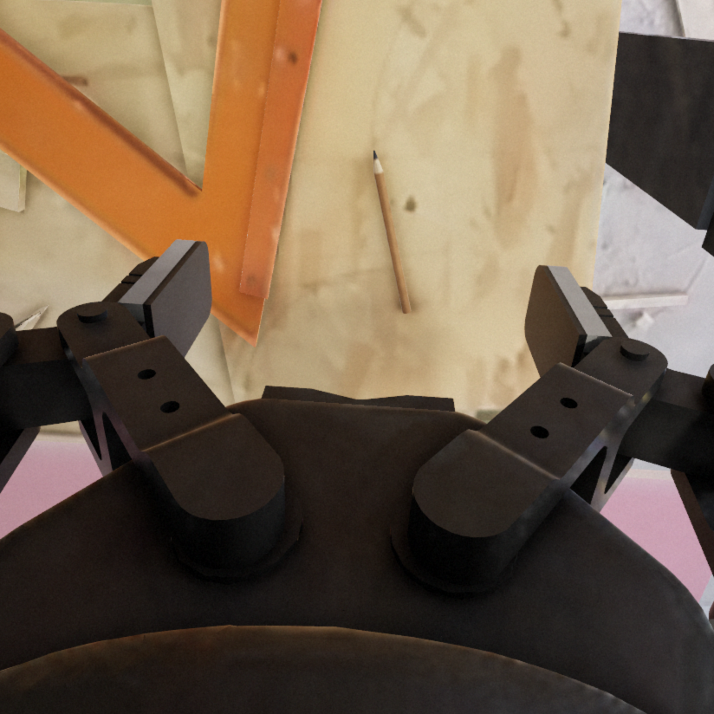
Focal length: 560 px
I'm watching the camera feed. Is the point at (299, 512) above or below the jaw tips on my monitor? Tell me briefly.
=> In the photo, the point at (299, 512) is below the jaw tips.
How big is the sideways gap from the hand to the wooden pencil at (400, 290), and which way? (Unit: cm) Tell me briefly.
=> About 1.2 cm to the right, I think.
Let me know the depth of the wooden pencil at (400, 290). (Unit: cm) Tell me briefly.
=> 45.7 cm or so.
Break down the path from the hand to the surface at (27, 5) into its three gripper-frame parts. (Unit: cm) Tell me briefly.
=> 25.0 cm to the left, 6.6 cm up and 29.2 cm forward from the fingertips.
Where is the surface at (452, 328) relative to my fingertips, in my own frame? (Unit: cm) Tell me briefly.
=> 5.6 cm to the right, 17.8 cm down and 27.1 cm forward in the hand's frame.
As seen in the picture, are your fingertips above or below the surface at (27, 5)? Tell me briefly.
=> The fingertips appear below the surface at (27, 5) in the picture.
